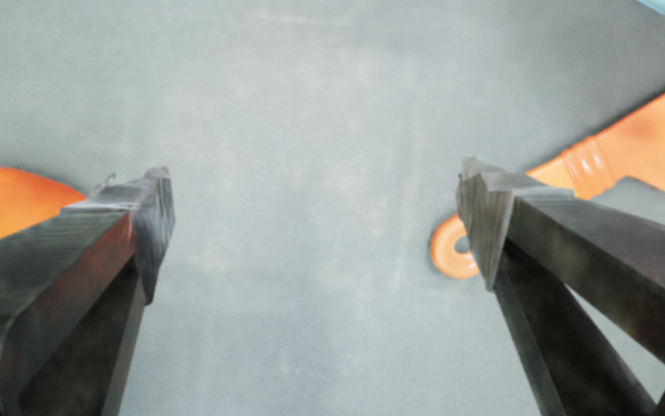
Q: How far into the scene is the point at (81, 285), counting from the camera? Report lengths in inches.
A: around 3.7 in
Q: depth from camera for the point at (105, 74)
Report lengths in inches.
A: around 9.3 in
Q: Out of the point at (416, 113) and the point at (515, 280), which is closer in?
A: the point at (515, 280)
